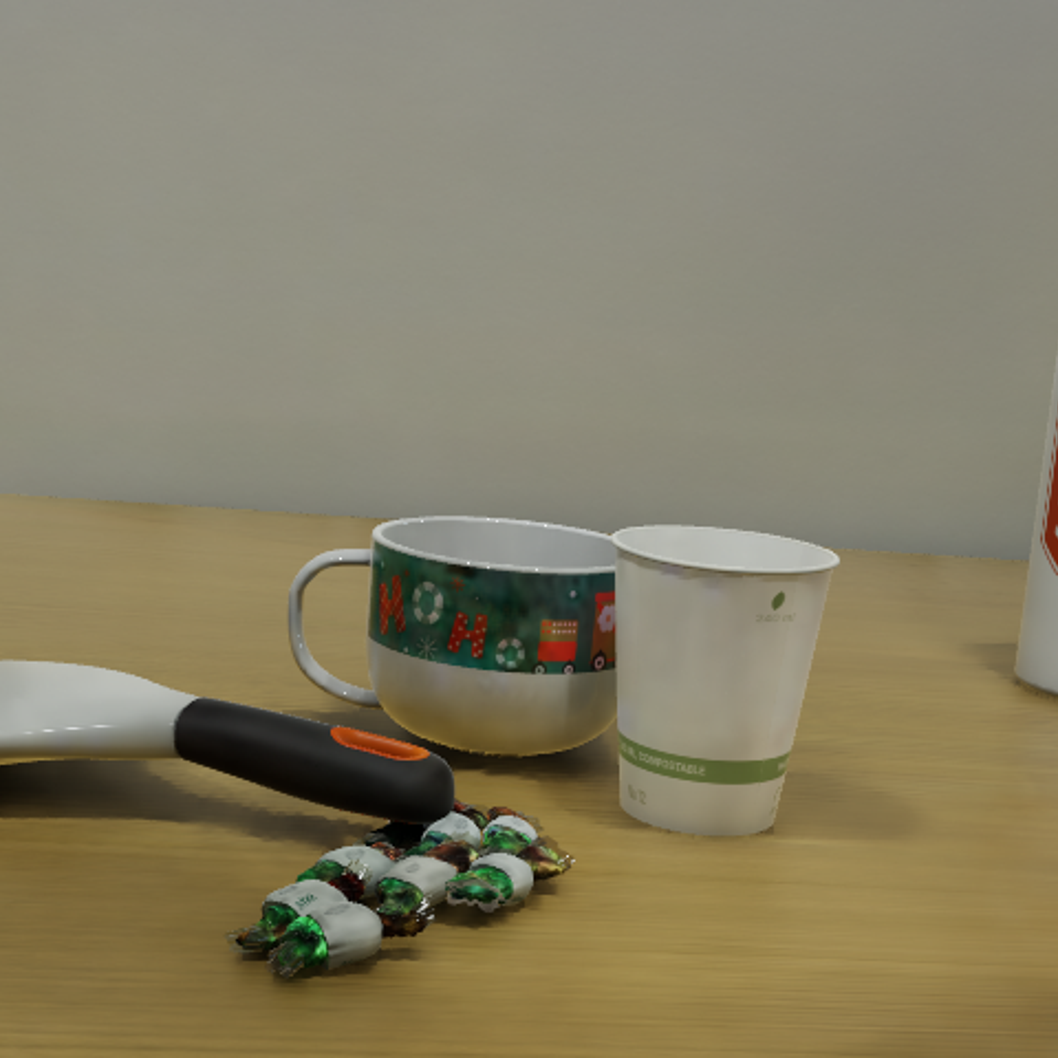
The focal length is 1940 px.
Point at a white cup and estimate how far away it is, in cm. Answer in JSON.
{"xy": [721, 657], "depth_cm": 72.1}
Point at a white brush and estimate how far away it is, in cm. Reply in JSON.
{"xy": [320, 761], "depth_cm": 68.4}
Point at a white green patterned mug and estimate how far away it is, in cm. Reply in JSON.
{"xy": [516, 673], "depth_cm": 78.4}
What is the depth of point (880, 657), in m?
1.08
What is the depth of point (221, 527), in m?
1.31
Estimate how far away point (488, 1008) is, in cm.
56.8
